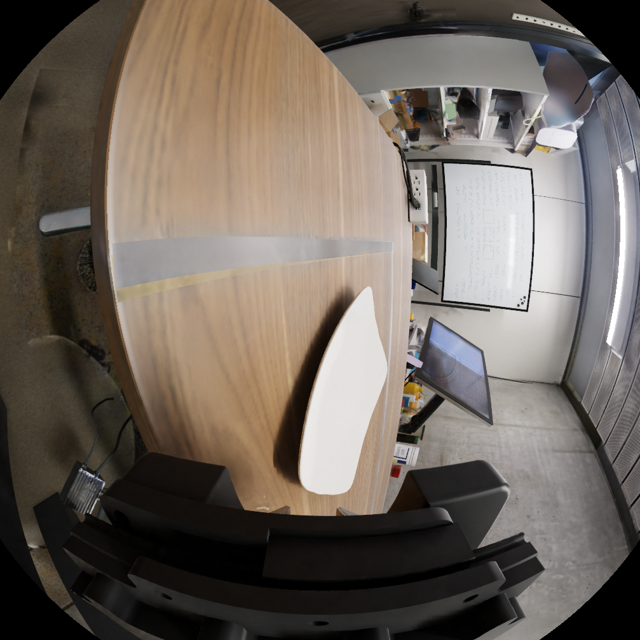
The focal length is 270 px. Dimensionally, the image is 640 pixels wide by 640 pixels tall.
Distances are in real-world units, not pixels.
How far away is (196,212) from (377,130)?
14.89 inches

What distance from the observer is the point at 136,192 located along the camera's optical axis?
0.259 feet

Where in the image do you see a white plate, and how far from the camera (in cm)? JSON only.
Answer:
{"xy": [360, 361], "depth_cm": 32.9}

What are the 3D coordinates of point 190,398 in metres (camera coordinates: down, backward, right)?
(0.038, -0.115, -0.063)

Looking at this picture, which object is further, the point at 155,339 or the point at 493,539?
the point at 493,539

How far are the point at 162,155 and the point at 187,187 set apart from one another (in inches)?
0.78

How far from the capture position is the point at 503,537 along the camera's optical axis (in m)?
0.784

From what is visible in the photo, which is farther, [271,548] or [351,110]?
[351,110]

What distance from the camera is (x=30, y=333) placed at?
1.545ft

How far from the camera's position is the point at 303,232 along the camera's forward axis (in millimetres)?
193

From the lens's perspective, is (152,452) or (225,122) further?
(225,122)

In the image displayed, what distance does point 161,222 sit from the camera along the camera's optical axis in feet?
0.302

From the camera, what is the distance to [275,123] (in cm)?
14.3

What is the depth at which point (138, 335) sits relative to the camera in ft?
0.294

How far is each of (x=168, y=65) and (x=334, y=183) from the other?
0.602ft

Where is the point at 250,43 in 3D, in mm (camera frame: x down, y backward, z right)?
(-178, -102, -45)

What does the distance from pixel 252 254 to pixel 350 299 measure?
0.165m

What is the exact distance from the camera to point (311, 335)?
0.222m
